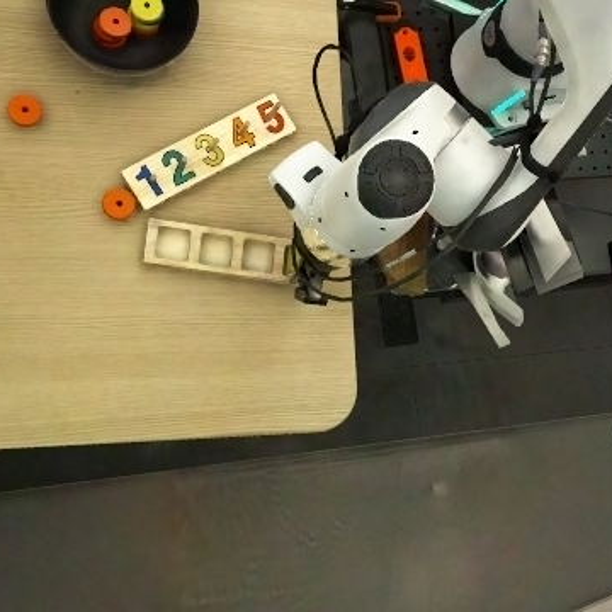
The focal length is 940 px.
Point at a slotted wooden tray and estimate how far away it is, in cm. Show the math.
Position in the image: (189, 254)
Endpoints: (146, 241), (287, 261)
Size in the image = sqrt((287 - 146)^2 + (261 - 241)^2) = 142 px
Physical size ≈ 16.7 cm
Depth = focal length * physical size / size in the image = 940 * 16.7 / 142 = 110.5 cm
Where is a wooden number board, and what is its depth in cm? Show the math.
Position in the image: (223, 152)
Endpoints: (132, 192), (287, 112)
Size in the image = sqrt((287 - 132)^2 + (192 - 112)^2) = 174 px
Physical size ≈ 21.8 cm
Depth = focal length * physical size / size in the image = 940 * 21.8 / 174 = 117.8 cm
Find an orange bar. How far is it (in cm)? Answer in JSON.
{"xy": [405, 43], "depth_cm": 136.9}
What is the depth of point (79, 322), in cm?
106.4
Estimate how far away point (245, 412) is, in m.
1.11
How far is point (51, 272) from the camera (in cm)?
106.3
